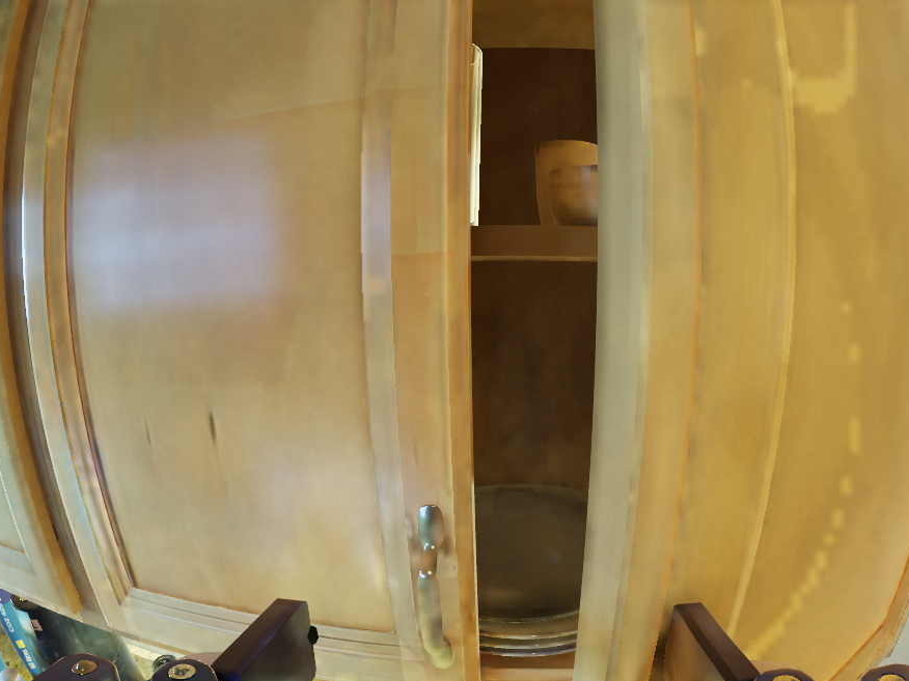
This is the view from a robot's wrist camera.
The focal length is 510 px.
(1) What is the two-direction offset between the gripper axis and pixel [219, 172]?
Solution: Left by 16.6 centimeters, then up by 18.8 centimeters
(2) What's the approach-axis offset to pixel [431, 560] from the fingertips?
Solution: Approx. 15.7 centimeters
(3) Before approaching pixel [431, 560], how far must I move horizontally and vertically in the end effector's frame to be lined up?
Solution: Left by 3.9 centimeters, then down by 3.9 centimeters
